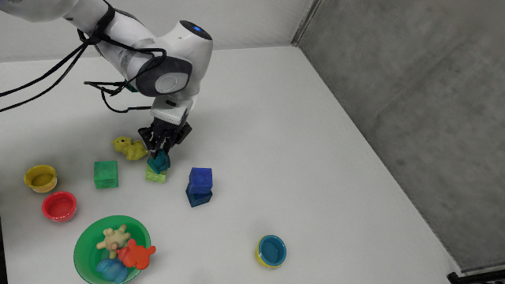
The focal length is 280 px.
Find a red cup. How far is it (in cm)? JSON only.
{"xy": [61, 203], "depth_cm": 69.4}
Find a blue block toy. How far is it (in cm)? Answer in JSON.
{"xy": [199, 186], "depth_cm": 73.5}
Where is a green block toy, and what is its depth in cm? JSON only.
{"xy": [106, 171], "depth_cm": 72.7}
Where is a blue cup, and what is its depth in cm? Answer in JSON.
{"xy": [280, 255], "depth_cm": 78.1}
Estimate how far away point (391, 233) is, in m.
0.99
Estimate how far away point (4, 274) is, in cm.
97.5
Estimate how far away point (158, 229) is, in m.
0.74
